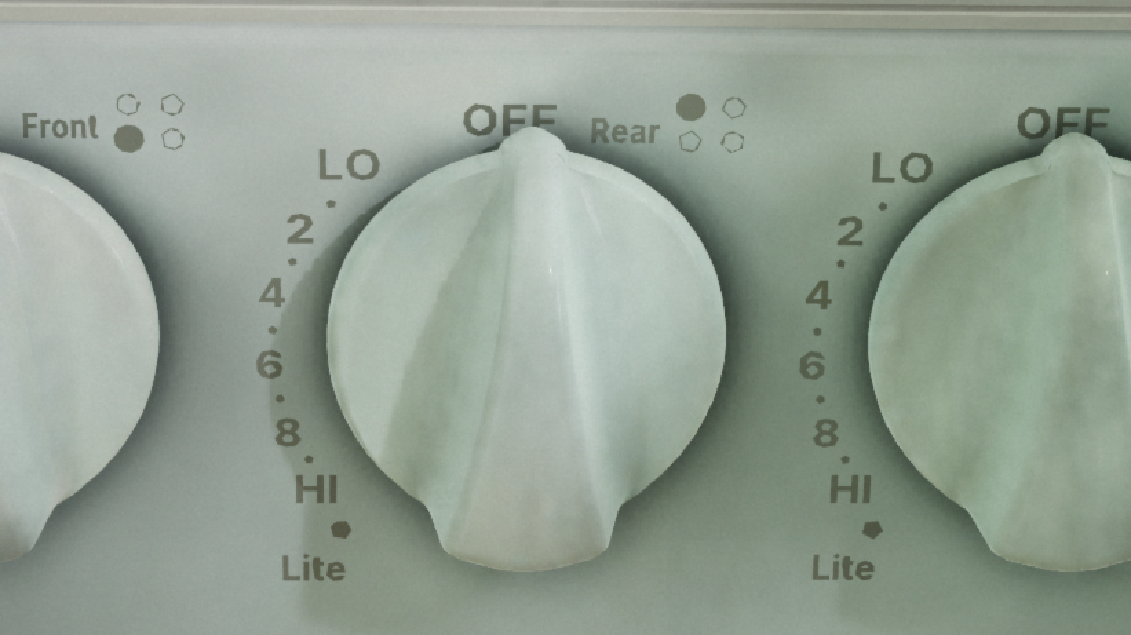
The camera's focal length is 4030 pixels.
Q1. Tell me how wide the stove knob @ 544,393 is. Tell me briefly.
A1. That'd be about 2.0 inches.

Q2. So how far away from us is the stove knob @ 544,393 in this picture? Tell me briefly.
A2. The stove knob @ 544,393 sits about 19.5 inches away.

